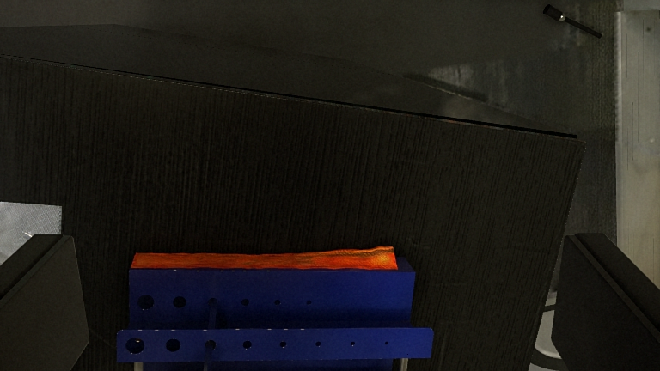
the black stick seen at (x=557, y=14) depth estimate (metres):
1.39
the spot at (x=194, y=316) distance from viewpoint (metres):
0.41
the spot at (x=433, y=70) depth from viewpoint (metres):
1.40
